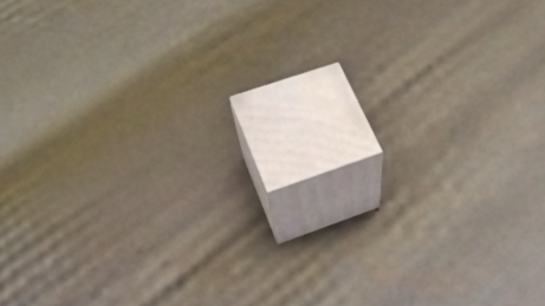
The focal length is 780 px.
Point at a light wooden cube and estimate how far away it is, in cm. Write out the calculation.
Location: (323, 129)
Endpoints: (285, 79), (337, 222)
Size in pixels = √((337 − 285)² + (222 − 79)²) = 152 px
Real size ≈ 4.0 cm
Distance from the camera = focal length × real size / size in pixels = 780 × 4.0 / 152 = 20.5 cm
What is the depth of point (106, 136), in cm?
22.2
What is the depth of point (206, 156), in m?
0.22
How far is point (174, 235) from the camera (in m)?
0.21
